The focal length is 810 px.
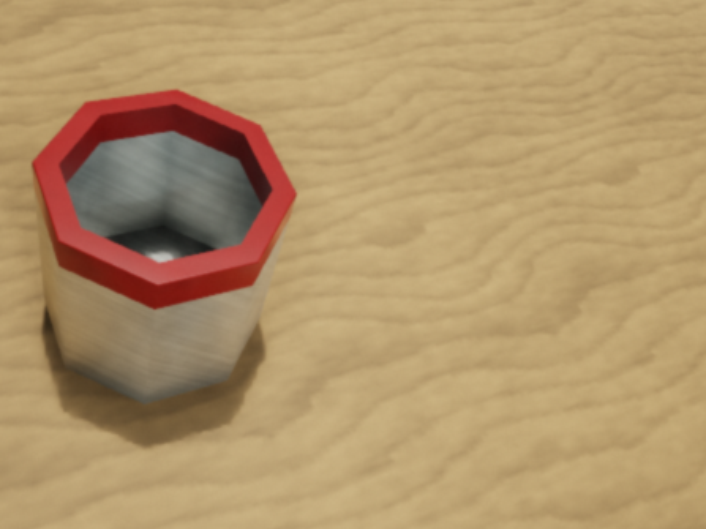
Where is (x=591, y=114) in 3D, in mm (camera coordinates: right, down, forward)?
(61, -38, 213)

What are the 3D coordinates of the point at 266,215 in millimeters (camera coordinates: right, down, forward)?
(-13, -7, 119)

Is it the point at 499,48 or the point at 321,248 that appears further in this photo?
the point at 499,48

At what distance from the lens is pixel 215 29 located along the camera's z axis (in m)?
0.20

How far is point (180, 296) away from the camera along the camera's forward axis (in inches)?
4.40

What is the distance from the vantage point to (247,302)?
0.12 meters

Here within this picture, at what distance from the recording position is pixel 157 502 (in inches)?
4.96

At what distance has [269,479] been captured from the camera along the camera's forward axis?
133 millimetres

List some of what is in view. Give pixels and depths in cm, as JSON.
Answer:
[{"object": "cup", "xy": [199, 248], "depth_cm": 15.1}]

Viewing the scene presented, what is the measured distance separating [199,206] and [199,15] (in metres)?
0.07

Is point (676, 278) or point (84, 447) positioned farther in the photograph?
point (676, 278)

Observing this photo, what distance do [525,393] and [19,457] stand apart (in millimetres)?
91

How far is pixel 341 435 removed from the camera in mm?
141

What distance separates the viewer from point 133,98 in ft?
0.41

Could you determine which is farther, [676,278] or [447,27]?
[447,27]

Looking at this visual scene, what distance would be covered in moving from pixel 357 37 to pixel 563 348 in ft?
0.31

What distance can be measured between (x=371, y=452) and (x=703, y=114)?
5.64 inches

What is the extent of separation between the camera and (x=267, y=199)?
0.396ft
